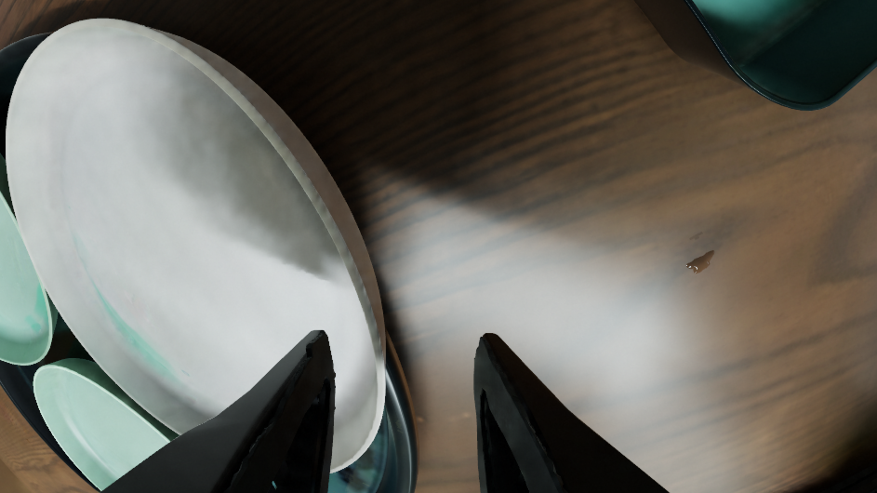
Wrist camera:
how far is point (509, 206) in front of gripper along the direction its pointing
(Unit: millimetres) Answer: 46 millimeters.
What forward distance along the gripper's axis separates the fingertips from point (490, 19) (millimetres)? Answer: 55 millimeters.
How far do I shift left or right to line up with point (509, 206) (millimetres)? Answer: Right by 31 millimeters.
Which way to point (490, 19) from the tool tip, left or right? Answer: Right.
